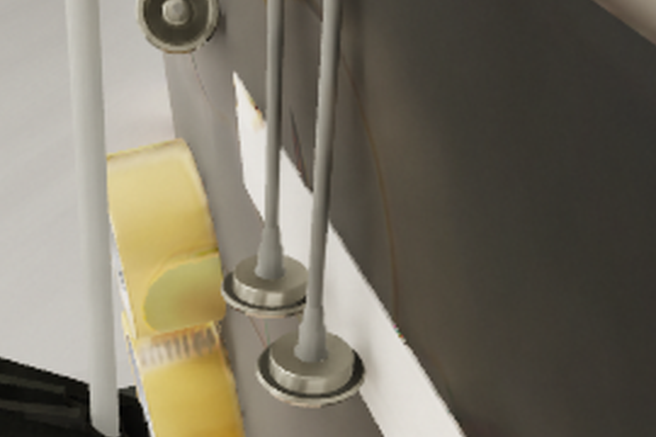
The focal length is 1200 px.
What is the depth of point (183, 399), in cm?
67.4
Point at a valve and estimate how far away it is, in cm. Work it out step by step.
Pixel: (168, 18)
Endpoints: (136, 10), (221, 10)
Apparent size = 221 − 136 = 85 px
Real size ≈ 3.2 cm
Depth = focal length × real size ÷ apparent size = 1200 × 3.2 ÷ 85 = 45.2 cm
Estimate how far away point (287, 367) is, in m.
0.344
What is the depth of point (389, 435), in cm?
34.9
